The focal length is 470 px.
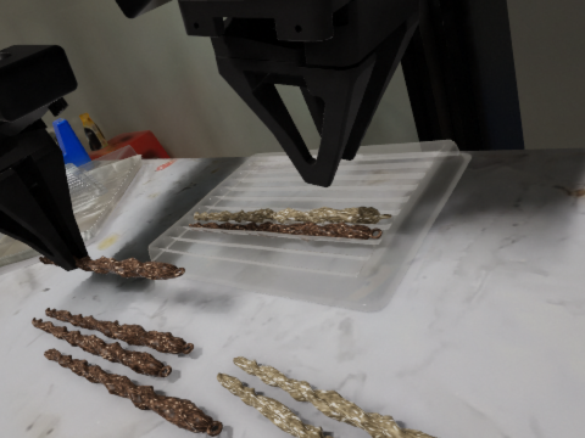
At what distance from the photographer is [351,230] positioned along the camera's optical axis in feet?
0.88

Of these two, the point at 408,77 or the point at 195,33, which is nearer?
the point at 195,33

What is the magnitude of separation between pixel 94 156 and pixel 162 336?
1.77 metres

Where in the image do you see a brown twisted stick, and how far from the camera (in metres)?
[165, 269], 0.246 metres

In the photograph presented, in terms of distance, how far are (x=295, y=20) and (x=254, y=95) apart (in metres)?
0.06

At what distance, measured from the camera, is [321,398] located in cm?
19.2

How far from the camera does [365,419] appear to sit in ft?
0.57

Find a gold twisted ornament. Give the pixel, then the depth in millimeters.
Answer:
(385, 425), 170 millimeters

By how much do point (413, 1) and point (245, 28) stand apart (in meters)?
0.07

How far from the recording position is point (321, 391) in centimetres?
19.5

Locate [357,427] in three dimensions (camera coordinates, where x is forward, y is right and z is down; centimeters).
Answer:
(18.3, 2.5, 8.0)

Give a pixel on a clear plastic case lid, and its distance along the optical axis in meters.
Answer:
[85, 212], 0.426 meters

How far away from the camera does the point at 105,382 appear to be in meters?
0.24

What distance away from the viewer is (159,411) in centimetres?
21.1

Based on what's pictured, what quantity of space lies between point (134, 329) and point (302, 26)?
198 millimetres

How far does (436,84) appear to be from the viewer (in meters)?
0.62

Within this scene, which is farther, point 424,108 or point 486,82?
point 424,108

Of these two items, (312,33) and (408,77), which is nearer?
(312,33)

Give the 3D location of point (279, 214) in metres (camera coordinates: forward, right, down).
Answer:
(0.309, -0.009, -0.003)

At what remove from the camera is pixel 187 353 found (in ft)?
0.80
